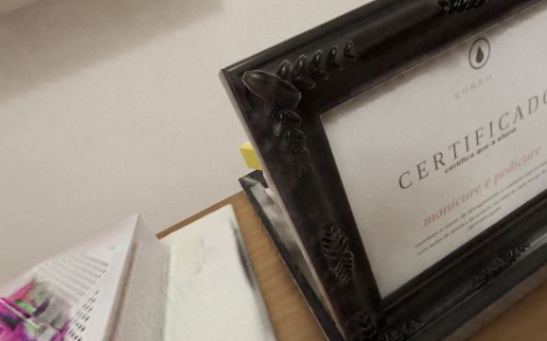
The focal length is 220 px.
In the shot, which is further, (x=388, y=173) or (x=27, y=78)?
(x=27, y=78)

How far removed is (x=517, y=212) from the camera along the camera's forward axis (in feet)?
0.573

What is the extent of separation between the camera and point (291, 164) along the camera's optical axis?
0.096m

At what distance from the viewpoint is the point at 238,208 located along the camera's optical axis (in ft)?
1.201

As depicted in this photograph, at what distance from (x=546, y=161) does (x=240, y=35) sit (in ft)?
2.554

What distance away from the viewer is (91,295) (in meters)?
0.191

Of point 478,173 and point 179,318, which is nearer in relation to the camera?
point 478,173

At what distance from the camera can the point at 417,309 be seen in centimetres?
15.3

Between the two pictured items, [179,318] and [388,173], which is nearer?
[388,173]

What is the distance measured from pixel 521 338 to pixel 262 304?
0.193m

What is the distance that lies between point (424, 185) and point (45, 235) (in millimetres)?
1151

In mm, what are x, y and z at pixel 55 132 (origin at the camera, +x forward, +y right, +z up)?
(644, -691, 119)

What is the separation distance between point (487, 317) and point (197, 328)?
9.55 inches

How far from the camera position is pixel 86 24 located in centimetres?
57.8

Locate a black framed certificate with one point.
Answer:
(468,175)

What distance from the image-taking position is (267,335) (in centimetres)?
19.1

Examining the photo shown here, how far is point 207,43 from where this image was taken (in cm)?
70.3

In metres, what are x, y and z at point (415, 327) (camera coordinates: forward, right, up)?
(0.157, 0.100, -0.112)
